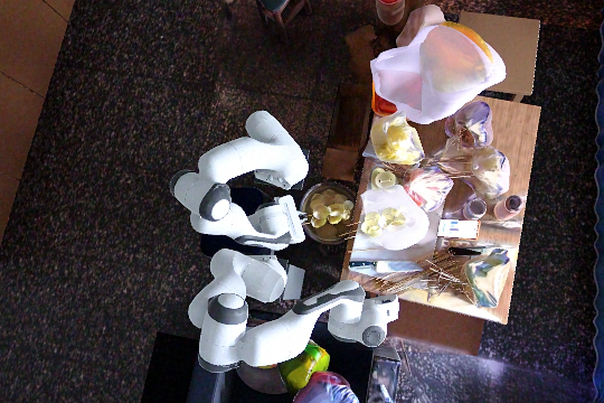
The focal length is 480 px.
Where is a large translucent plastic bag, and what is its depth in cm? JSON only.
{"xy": [425, 74], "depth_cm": 180.7}
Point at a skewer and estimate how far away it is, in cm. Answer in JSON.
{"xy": [330, 209], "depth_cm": 208.0}
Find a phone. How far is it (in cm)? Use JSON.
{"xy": [452, 228], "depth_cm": 185.0}
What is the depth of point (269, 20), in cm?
262.4
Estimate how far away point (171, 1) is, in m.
2.70
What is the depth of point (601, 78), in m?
2.29
